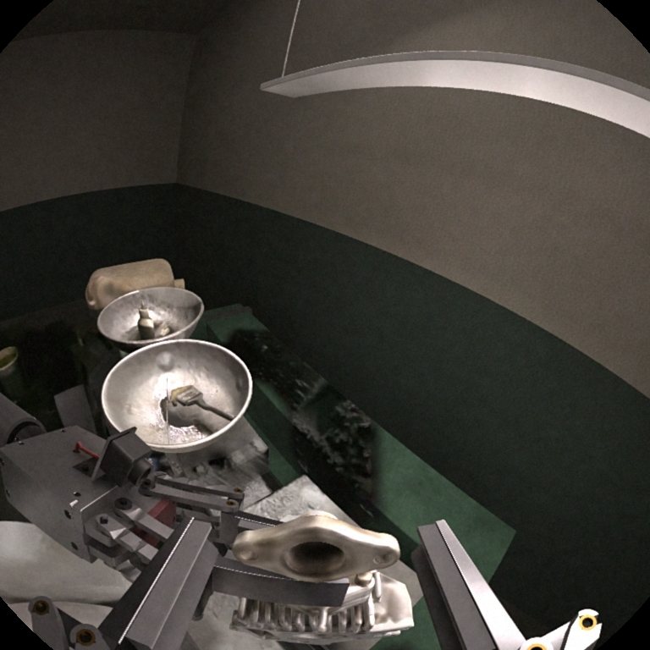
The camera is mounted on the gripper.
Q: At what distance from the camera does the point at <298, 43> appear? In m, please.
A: 0.996 metres
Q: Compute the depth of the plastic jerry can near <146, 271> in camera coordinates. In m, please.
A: 0.853 metres
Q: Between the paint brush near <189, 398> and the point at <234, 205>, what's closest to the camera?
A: the paint brush near <189, 398>
